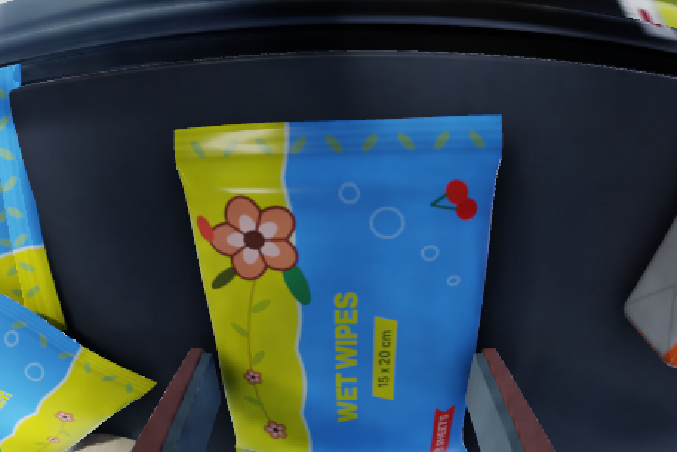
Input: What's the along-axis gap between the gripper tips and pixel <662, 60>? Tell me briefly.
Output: 0.3 inches forward.
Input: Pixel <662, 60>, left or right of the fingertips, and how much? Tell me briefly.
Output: My estimate is 4.2 inches right.
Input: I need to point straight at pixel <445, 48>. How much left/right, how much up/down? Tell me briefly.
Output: I'd say 1.1 inches right and 3.8 inches up.
